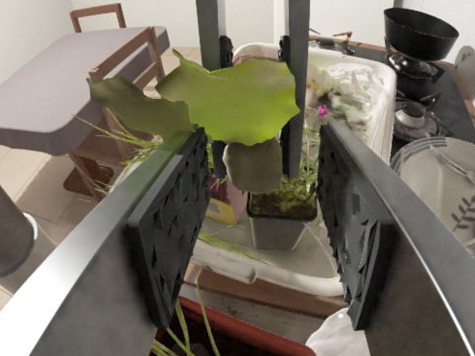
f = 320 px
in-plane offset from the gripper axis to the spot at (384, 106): 6.7 inches to the right, then 1.6 inches down.
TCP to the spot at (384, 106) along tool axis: 13.6 inches.
